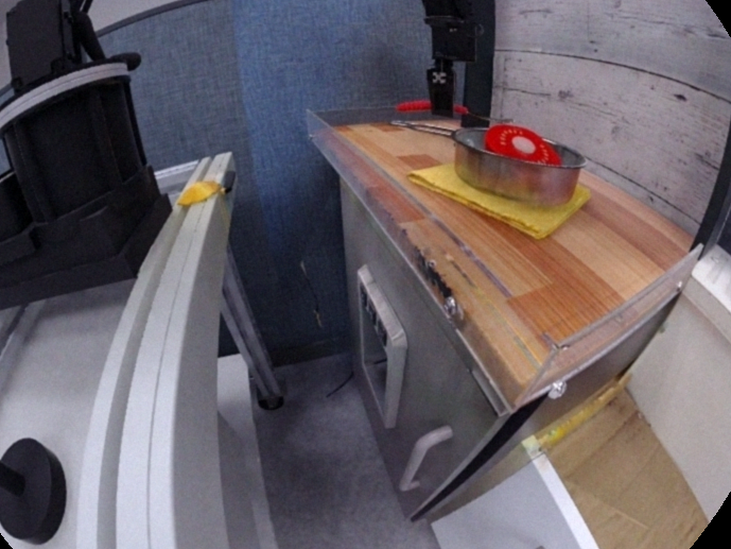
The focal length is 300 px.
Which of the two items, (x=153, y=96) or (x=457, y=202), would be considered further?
(x=153, y=96)

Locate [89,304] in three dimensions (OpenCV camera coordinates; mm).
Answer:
(-221, 26, 173)

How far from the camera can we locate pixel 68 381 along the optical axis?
116 millimetres

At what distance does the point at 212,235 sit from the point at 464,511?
387mm

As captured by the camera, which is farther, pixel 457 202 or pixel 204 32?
pixel 204 32

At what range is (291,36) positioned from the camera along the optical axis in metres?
0.340

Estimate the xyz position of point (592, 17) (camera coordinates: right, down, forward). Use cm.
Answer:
(23.2, -25.0, 16.3)

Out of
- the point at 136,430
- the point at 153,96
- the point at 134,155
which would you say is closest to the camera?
the point at 136,430

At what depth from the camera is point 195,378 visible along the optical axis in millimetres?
105

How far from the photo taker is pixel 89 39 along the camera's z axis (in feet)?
0.272

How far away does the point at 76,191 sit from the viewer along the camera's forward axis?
0.101m

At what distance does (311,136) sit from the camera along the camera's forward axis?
34.6 cm

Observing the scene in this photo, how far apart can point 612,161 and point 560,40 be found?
0.146m

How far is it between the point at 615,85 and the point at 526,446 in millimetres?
322

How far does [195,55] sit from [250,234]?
0.320 metres

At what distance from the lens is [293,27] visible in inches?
13.06

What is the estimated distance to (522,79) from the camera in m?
0.295
